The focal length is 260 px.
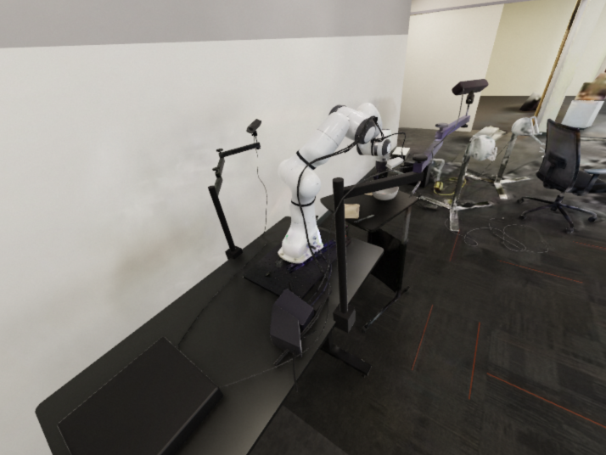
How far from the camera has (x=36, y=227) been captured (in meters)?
1.128

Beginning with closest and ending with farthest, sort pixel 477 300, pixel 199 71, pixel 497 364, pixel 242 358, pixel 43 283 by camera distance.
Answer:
pixel 242 358
pixel 43 283
pixel 199 71
pixel 497 364
pixel 477 300

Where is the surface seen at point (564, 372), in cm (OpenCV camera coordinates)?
(166.5, 91.3, 155.7)

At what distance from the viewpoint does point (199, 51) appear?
1.474 m

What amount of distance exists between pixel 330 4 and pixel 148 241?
2532mm

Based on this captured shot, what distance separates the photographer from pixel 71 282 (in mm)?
1278

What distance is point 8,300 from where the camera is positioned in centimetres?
111.7

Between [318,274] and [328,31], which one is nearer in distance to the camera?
[318,274]

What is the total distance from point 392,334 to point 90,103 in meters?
2.228

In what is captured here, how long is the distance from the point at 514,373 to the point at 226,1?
2909 millimetres

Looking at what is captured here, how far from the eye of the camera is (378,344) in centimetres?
185.4

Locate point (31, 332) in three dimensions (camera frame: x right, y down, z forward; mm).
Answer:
(-1214, 470, 1207)

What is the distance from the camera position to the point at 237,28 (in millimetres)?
1626

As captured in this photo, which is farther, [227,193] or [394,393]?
[227,193]

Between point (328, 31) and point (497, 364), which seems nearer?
point (497, 364)

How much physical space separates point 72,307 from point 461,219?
11.486 feet

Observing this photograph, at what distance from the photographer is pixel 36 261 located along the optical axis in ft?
3.789

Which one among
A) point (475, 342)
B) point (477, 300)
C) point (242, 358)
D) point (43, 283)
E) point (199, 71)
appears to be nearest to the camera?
point (242, 358)

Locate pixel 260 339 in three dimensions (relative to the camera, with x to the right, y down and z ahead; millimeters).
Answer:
(-144, 389, 899)

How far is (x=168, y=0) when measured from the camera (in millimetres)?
1291

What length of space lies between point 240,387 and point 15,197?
1.152 meters

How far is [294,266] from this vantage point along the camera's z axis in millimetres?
1116

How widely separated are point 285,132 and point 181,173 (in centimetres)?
103.1
